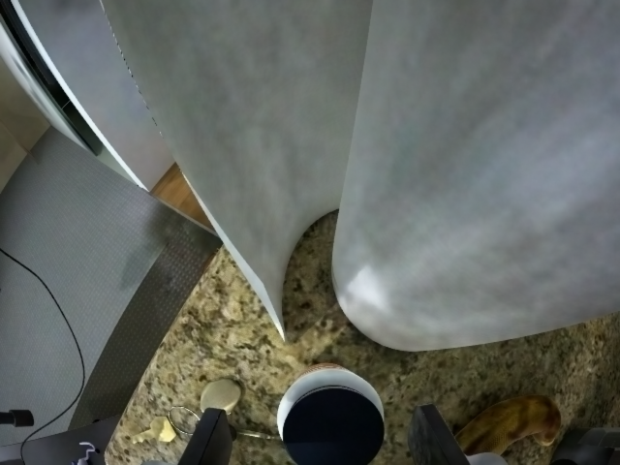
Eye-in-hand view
Question: Looking at this photo, would you say the banana at <499, 428> is nearer to the camera than the spot at <239, 180>?
Answer: no

Question: Looking at this photo, would you say the spot at <208, 329> is nearer to the camera than the spot at <210, 425>?
Answer: no

Question: Looking at this photo, would you say the spot at <471, 12> is nearer to the camera than the spot at <361, 442>?
Answer: yes

Question: Looking at this photo, would you say the spot at <565, 90> is nearer to the camera than the spot at <376, 27>?
Answer: yes

Question: Tell me how far it is between the spot at <239, 180> and the banana at <499, 428>.
Answer: 0.230 m

Question: What's the as-the-crow-flies distance from the spot at <210, 425> to the spot at <565, 90>?
Answer: 0.107 m

